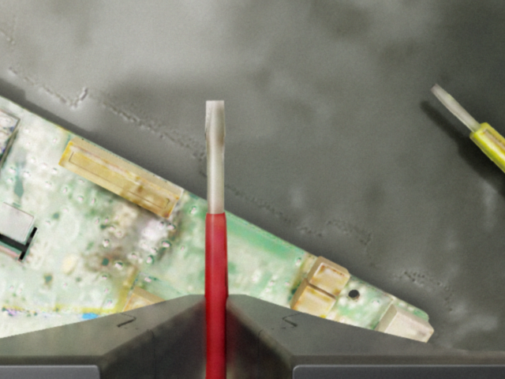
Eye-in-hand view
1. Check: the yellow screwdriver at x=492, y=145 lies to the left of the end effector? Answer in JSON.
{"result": false}
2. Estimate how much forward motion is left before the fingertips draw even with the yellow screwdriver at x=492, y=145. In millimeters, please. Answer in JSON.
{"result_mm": 45}
